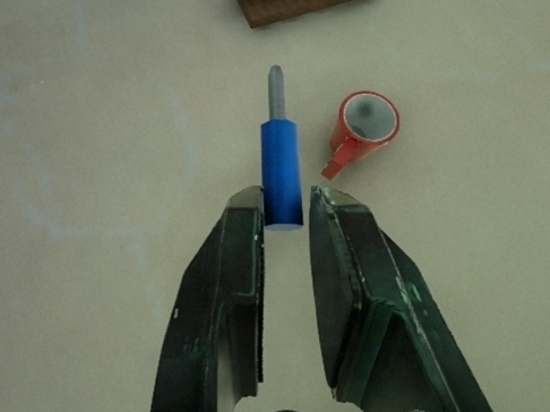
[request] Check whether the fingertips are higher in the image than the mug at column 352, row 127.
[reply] no
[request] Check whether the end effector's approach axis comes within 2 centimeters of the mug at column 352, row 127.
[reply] no
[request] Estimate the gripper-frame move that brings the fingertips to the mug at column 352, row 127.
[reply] right: 4.3 centimeters / down: 1.1 centimeters / forward: 7.8 centimeters
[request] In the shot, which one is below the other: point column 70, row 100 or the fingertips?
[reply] the fingertips
